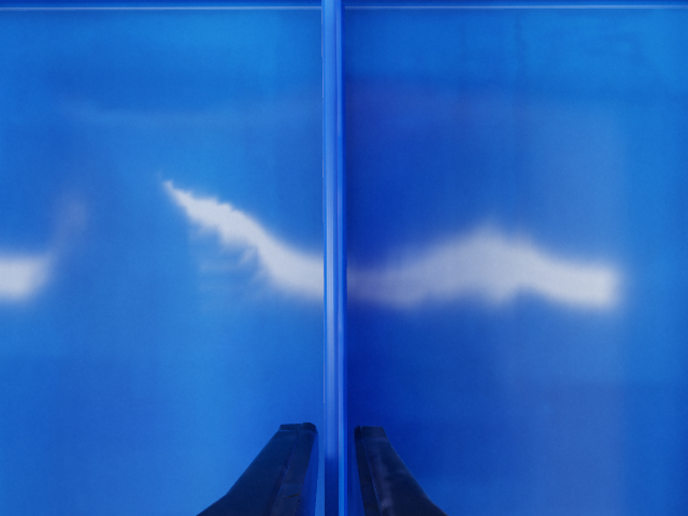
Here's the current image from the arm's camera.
In this image, the depth of the spot at pixel (x=252, y=109) is roughly 7.0 inches.
The depth of the spot at pixel (x=118, y=355) is 7.0 inches.
The depth of the spot at pixel (x=463, y=286) is 7.0 inches.
The picture puts the spot at pixel (x=124, y=342) at a depth of 7.0 inches.
The spot at pixel (x=386, y=30) sits 7.0 inches from the camera.
Taking depth into account, the spot at pixel (x=118, y=355) and the spot at pixel (x=386, y=30) are 3.6 inches apart.
